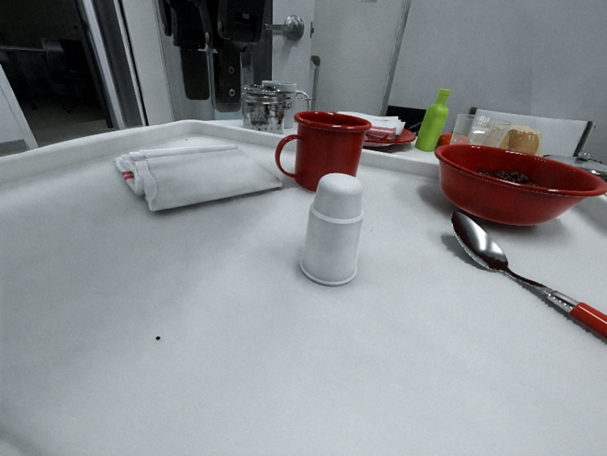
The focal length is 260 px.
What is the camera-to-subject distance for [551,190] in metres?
0.227

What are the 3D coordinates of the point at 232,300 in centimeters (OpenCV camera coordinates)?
(-4.5, 4.6, 16.6)

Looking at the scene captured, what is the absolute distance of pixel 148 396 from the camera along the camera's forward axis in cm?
11.6

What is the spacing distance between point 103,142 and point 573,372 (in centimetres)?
50.3

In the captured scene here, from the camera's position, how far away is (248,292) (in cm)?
17.2

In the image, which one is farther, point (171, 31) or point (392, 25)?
point (392, 25)

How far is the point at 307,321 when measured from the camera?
0.157m

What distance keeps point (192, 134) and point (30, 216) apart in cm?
31.2

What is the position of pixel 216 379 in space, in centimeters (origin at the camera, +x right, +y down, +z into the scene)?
(-4.2, 7.3, 12.5)

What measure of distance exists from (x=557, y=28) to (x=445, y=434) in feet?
4.990

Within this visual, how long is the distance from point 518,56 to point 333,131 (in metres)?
1.296

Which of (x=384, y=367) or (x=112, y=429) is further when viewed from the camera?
(x=384, y=367)

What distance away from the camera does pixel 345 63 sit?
4.046 feet

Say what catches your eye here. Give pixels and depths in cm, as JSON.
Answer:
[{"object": "white bottle", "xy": [325, 260], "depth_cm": 17.5}, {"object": "red bowl", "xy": [491, 201], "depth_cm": 26.3}, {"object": "red mug", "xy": [341, 137], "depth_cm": 27.7}, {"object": "spoon", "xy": [482, 241], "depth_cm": 23.8}, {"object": "white folded towel", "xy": [201, 167], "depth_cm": 33.2}]

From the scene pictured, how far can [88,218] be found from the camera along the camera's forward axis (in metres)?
0.230

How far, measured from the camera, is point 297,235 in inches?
9.23

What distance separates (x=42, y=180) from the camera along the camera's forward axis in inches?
11.18

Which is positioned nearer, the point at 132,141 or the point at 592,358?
the point at 592,358
